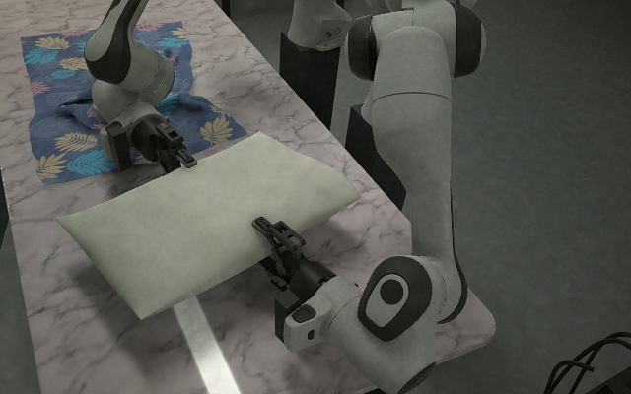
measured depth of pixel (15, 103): 1.2 m
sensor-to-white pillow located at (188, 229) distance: 0.8 m
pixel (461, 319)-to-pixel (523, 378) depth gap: 0.7 m
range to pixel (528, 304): 1.8 m
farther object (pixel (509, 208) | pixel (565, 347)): Pixel (509, 208)
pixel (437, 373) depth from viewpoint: 1.6 m
